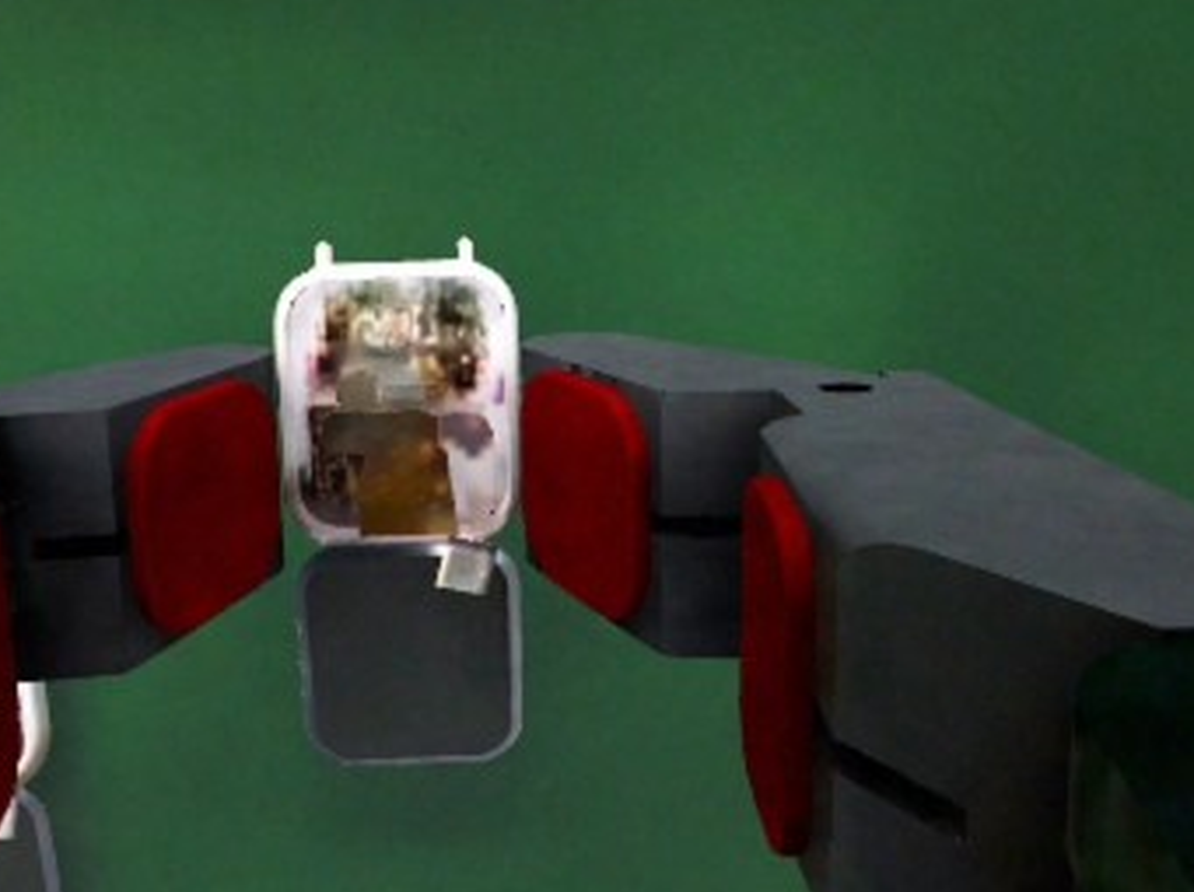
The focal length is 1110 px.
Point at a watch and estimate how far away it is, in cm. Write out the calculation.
Position in the image: (383, 421)
Edge pixels: (393, 263), (413, 762)
Size in the image = sqrt((413 - 393)^2 + (762 - 263)^2) = 499 px
Real size ≈ 8.2 cm
Depth = focal length * real size / size in the image = 1110 * 8.2 / 499 = 18.2 cm
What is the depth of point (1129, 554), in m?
0.073
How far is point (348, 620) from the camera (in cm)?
17.5
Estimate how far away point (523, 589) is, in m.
0.218
